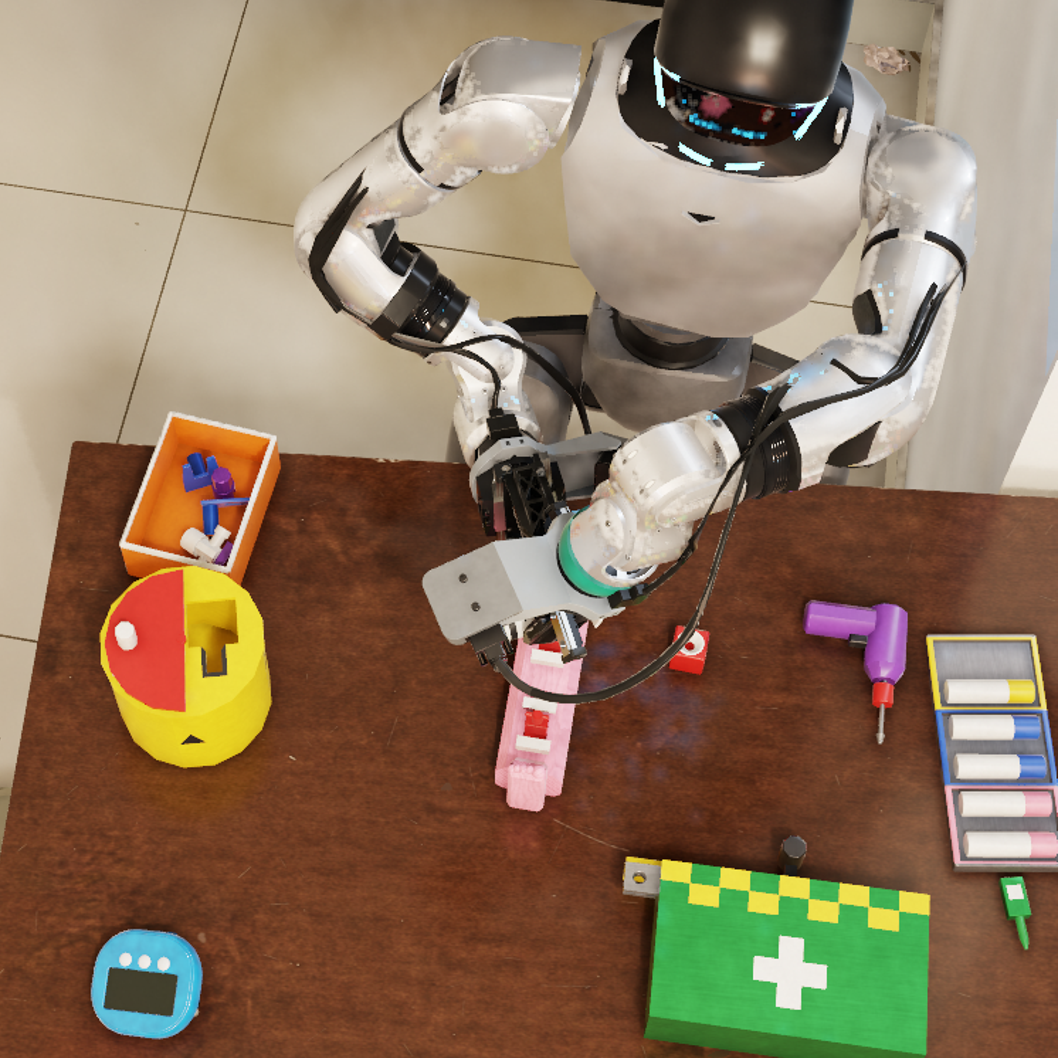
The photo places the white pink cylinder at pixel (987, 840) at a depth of 5 feet.
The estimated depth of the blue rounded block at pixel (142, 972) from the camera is 5 feet.
